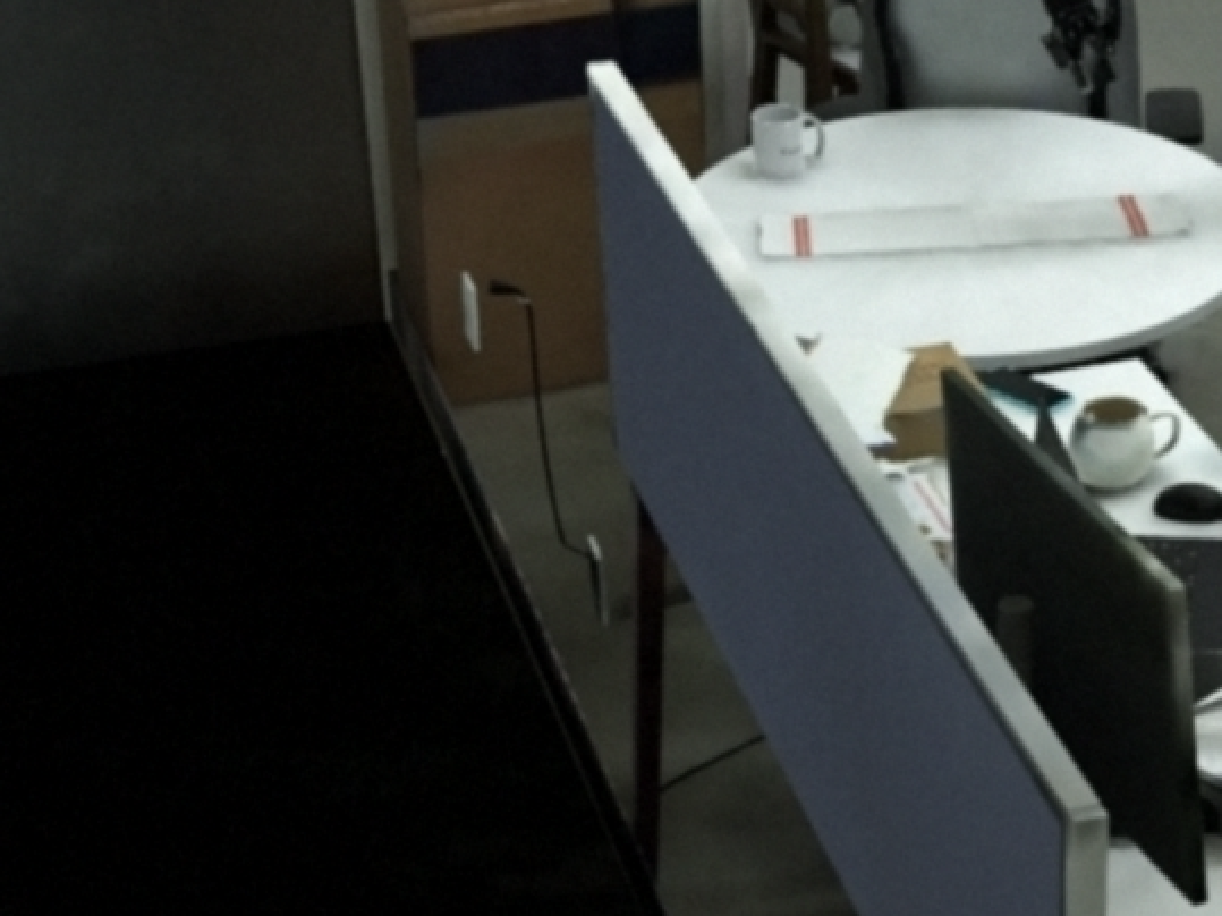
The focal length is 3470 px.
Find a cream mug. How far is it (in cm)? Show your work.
Location: (1098, 461)
Opposite edges: (1109, 487), (1134, 399)
Apparent size = sqrt((1134 - 1109)**2 + (487 - 399)**2) = 91 px
Actual size ~ 12.6 cm
Distance = focal length * actual size / apparent size = 3470 * 12.6 / 91 = 480.5 cm
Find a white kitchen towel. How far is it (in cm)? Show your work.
Location: (1075, 223)
Opposite edges: (759, 237), (1185, 212)
Apparent size = sqrt((1185 - 759)**2 + (237 - 212)**2) = 427 px
Actual size ~ 65.5 cm
Distance = focal length * actual size / apparent size = 3470 * 65.5 / 427 = 532.3 cm
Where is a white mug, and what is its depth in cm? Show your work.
Location: (769, 125)
Opposite edges: (787, 104), (787, 179)
Apparent size = 179 - 104 = 75 px
Actual size ~ 12.3 cm
Distance = focal length * actual size / apparent size = 3470 * 12.3 / 75 = 569.1 cm
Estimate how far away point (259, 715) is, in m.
5.54
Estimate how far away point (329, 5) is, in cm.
643.9
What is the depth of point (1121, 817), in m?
3.63
